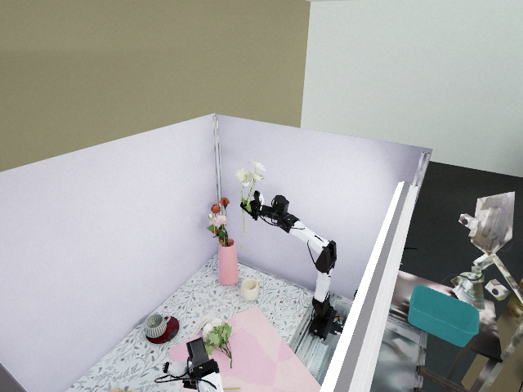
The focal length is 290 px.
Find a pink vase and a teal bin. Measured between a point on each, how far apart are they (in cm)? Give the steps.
Pink vase: pixel (226, 260), depth ≈ 164.9 cm
Teal bin: pixel (453, 312), depth ≈ 153.2 cm
Gap across the image ≈ 122.4 cm
Depth gap = 164.9 − 153.2 = 11.7 cm
Total distance = √(gap across the image² + depth gap²) = √(122.4² + 11.7²) = 123.0 cm
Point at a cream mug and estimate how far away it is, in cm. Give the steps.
Position in the image: (252, 291)
Edges: (251, 278), (251, 300)
Size in pixels = 300 − 278 = 22 px
True size ≈ 11.7 cm
Depth = focal length × true size ÷ size in pixels = 290 × 11.7 ÷ 22 = 154.2 cm
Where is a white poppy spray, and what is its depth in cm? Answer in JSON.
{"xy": [241, 173], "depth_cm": 137.1}
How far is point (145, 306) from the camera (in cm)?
151.1
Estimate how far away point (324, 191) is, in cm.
145.8
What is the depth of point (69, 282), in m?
1.106
